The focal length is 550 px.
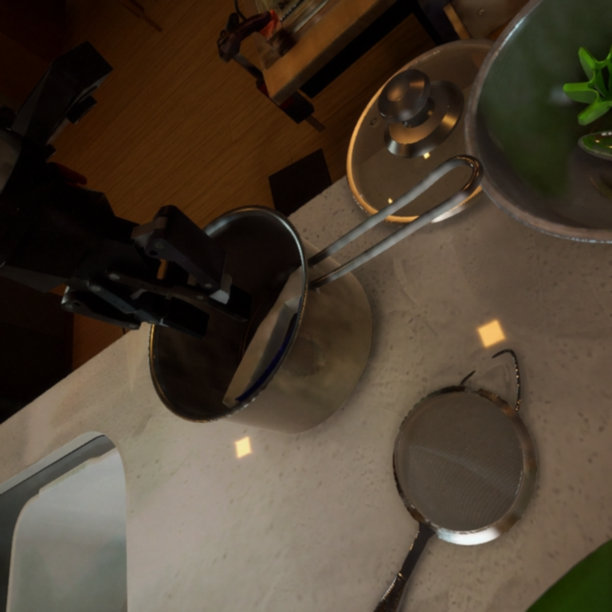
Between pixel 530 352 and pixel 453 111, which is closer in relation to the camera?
pixel 530 352

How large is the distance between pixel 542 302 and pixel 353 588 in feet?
0.792

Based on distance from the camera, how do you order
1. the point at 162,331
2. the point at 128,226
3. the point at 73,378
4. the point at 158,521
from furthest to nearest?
1. the point at 73,378
2. the point at 158,521
3. the point at 162,331
4. the point at 128,226

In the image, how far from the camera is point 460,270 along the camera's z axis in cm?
41.8

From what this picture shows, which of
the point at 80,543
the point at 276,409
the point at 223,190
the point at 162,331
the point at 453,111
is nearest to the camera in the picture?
the point at 276,409

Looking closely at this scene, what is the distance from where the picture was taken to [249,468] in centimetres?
49.3

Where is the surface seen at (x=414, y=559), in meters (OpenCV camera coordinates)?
(0.073, 0.170, 0.367)

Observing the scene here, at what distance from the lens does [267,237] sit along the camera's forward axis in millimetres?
474

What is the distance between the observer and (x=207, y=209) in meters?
2.328

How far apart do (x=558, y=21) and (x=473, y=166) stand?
0.494ft

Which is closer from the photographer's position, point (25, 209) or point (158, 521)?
point (25, 209)

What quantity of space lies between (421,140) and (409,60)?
158.0 centimetres

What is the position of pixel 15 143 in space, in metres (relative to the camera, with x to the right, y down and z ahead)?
(-0.160, -0.090, 0.302)

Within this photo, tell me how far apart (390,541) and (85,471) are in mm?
475

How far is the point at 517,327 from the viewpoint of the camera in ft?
1.234

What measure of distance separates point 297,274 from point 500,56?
23.1cm

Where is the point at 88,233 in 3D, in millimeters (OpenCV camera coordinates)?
(-129, -43, 324)

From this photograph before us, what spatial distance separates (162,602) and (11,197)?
397mm

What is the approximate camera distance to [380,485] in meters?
0.405

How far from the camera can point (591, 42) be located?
37.0 centimetres

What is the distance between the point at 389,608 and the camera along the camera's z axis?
1.200 feet

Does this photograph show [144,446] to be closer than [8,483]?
Yes

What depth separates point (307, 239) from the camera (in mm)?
536
